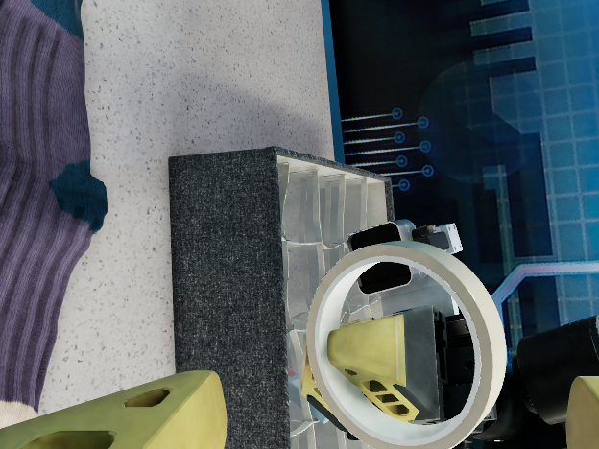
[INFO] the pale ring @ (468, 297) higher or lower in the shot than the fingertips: higher
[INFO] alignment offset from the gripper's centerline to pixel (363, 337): left 1.3 cm, down 11.6 cm
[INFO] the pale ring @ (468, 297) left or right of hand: right
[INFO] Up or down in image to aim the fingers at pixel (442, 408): down
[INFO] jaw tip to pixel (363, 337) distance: 19.0 cm
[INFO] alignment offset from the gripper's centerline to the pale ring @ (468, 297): right 3.3 cm, down 7.2 cm
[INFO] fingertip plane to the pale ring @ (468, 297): 12.5 cm
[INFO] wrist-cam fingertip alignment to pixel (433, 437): right 2.0 cm, down 13.1 cm
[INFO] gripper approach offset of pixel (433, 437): 10.5 cm
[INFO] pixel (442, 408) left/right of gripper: right
